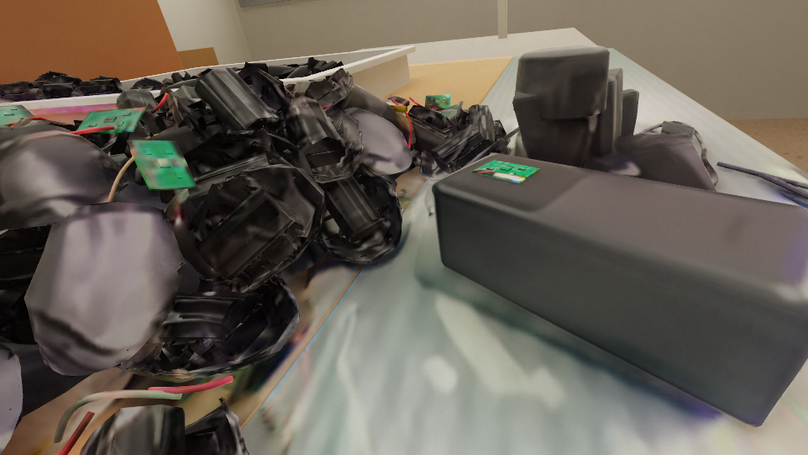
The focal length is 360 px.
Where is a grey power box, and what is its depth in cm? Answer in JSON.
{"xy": [626, 259], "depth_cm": 11.1}
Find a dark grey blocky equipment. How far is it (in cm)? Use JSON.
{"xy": [578, 94], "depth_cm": 18.3}
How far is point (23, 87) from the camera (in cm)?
56.4
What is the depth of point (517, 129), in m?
0.307
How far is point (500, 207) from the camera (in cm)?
14.3
